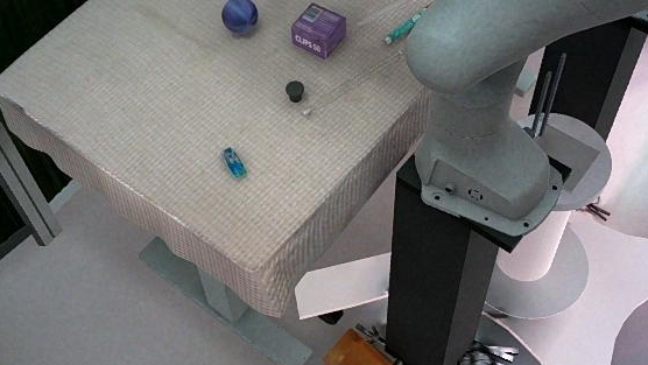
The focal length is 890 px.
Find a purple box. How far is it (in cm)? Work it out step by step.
Location: (324, 30)
Opposite edges: (297, 19), (341, 41)
Apparent size = sqrt((341 - 297)**2 + (41 - 19)**2) = 49 px
Actual size ~ 8.6 cm
Distance = focal length * actual size / apparent size = 890 * 8.6 / 49 = 156.2 cm
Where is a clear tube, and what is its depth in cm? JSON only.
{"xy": [332, 97], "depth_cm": 146.8}
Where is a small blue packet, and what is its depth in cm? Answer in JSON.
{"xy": [236, 165], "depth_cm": 140.8}
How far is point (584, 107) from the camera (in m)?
1.773
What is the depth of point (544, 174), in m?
1.293
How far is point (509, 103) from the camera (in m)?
1.211
